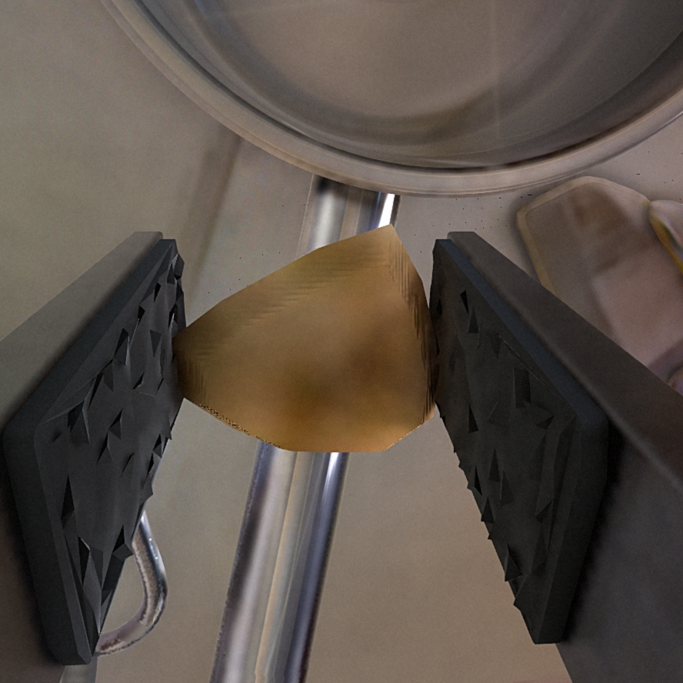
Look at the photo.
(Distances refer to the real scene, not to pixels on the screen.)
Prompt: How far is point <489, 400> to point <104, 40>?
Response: 19.2 cm

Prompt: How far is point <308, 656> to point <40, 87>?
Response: 18.8 cm

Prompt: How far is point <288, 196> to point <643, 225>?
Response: 12.8 cm

